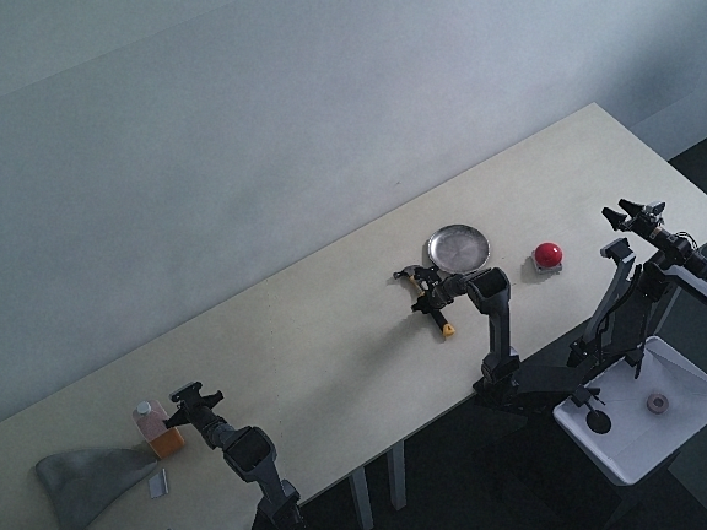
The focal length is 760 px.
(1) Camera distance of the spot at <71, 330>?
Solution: 2.13 metres.
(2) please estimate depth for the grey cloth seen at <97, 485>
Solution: 2.05 metres.
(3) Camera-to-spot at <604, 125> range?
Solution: 2.75 metres.
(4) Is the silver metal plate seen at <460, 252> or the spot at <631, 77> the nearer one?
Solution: The silver metal plate seen at <460, 252>.
